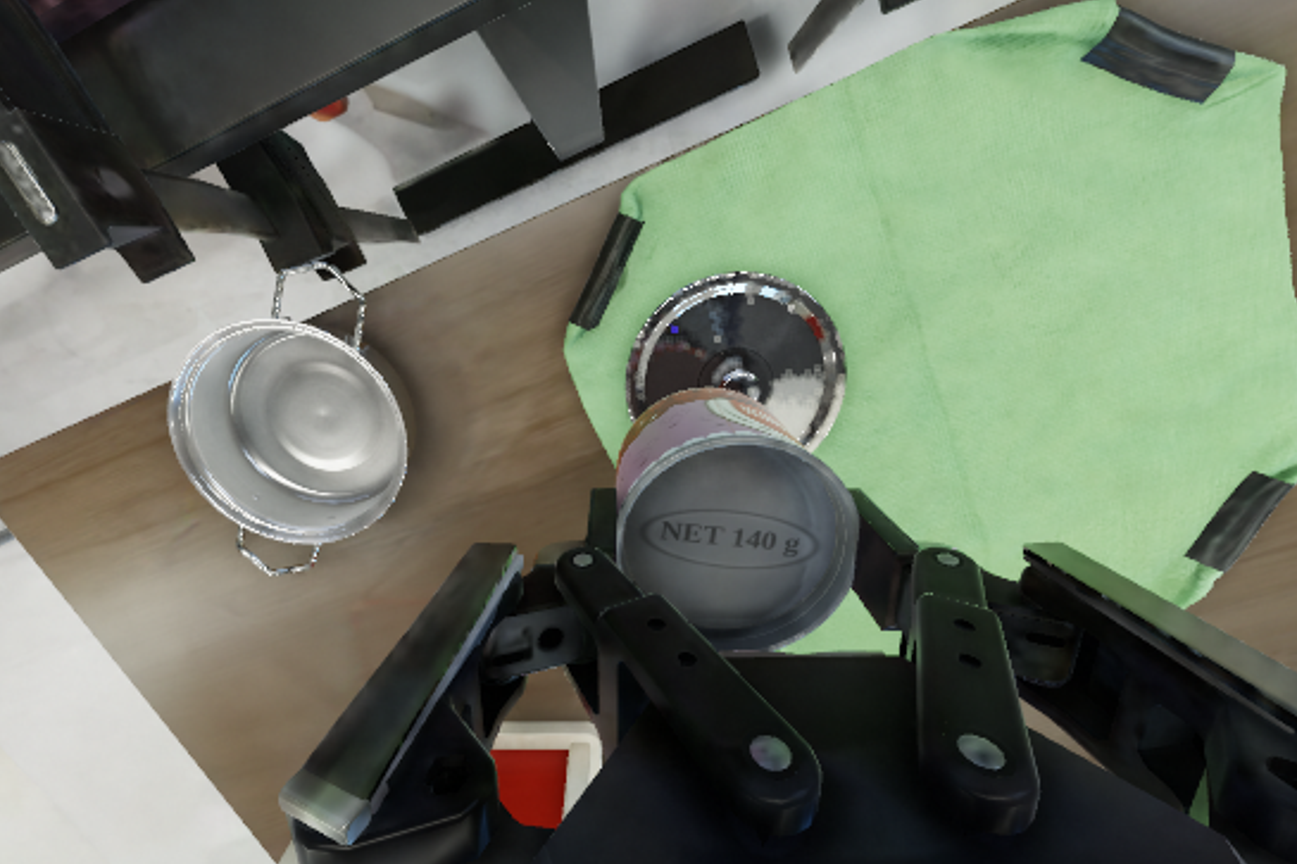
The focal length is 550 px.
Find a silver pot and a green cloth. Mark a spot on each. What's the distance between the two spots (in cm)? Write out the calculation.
Silver pot: at (305, 401), depth ≈ 25.5 cm
Green cloth: at (1057, 362), depth ≈ 24.4 cm
Difference in the image plane ≈ 34.0 cm
Depth difference = 25.5 − 24.4 = 1.1 cm
Straight-line distance = √(difference in the image plane² + depth difference²) = √(34.0² + 1.1²) = 34.0 cm
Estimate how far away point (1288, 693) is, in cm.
7.5
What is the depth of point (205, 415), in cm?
24.1
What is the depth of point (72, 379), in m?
1.003
